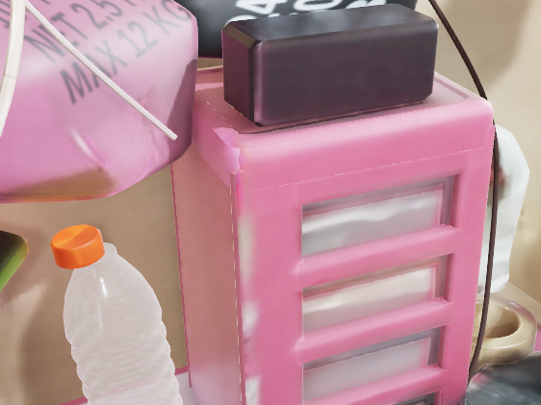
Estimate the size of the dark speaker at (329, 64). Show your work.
Actual size ≈ 13.1 cm
Edges: (223, 76), (435, 53)
Size in the image = sqrt((435 - 223)^2 + (76 - 53)^2) = 213 px
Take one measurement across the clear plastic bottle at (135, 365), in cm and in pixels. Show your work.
Actual size ≈ 6.0 cm
Edges: (80, 379), (171, 357)
Size in the image = sqrt((171 - 80)^2 + (379 - 357)^2) = 94 px
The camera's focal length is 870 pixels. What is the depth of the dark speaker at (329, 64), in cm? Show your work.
Distance = focal length * actual size / size in the image = 870 * 13.1 / 213 = 53.5 cm
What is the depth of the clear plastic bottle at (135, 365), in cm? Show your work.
Distance = focal length * actual size / size in the image = 870 * 6.0 / 94 = 55.5 cm
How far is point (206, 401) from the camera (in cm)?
69.2
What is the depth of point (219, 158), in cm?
51.2
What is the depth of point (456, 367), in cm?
64.4
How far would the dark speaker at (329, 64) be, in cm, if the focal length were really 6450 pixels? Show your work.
Distance = focal length * actual size / size in the image = 6450 * 13.1 / 213 = 396.7 cm
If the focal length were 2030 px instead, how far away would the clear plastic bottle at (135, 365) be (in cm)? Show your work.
Distance = focal length * actual size / size in the image = 2030 * 6.0 / 94 = 129.6 cm
